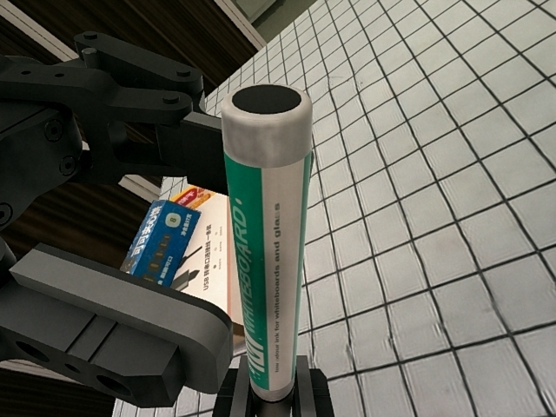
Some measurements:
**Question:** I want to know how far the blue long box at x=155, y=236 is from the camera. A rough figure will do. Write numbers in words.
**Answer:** Forty-six centimetres.

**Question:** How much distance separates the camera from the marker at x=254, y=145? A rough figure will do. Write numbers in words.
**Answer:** Six centimetres.

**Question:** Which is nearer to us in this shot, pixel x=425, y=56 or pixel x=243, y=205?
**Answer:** Pixel x=243, y=205.

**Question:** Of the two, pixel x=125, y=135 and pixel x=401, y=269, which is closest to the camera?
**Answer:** Pixel x=125, y=135.

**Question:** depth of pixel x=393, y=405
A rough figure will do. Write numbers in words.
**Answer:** Twenty-six centimetres.

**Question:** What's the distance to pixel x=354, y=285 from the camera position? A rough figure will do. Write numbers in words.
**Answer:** Thirty-three centimetres.

